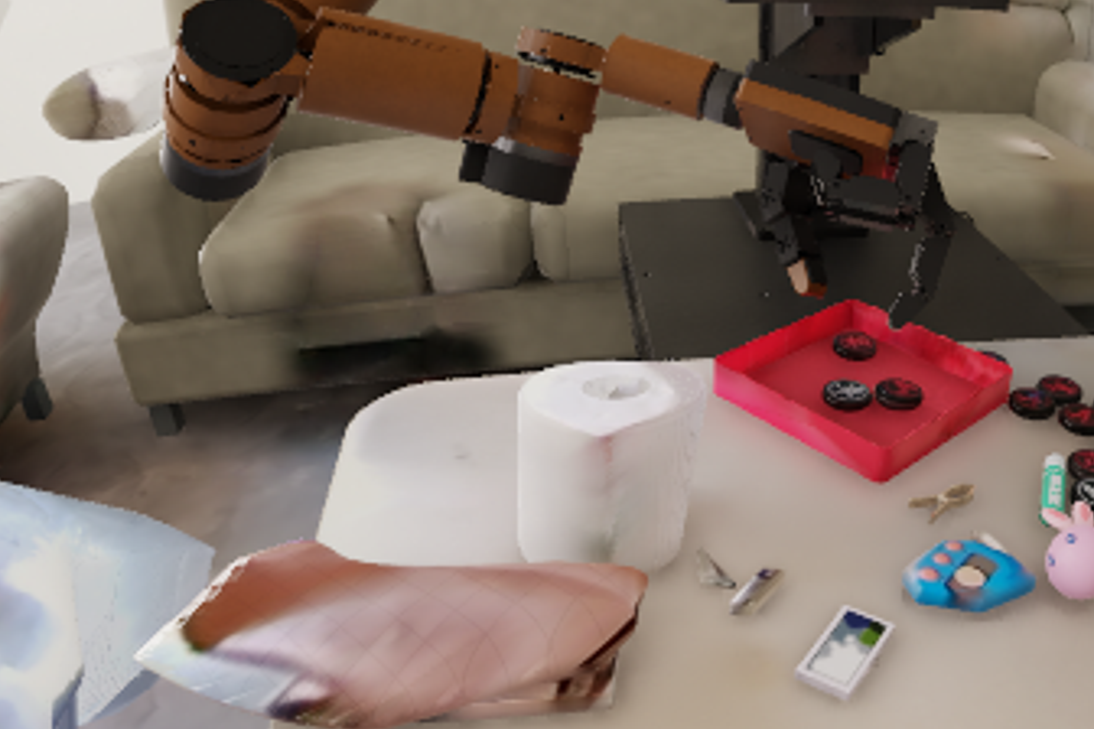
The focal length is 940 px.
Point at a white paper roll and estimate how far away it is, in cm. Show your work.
Position in the image: (617, 470)
Edges: (517, 468), (692, 468)
Span in the image = 692 - 517 = 175 px
Real span ≈ 11.3 cm
Distance = focal length * real span / span in the image = 940 * 11.3 / 175 = 60.7 cm
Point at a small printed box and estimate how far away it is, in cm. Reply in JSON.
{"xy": [844, 639], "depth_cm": 56.7}
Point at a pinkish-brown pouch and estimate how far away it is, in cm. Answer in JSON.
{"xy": [529, 623], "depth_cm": 51.8}
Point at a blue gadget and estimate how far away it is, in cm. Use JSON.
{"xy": [975, 567], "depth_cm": 60.4}
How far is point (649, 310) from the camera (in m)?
1.12
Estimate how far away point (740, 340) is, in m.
1.05
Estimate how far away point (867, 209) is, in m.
0.65
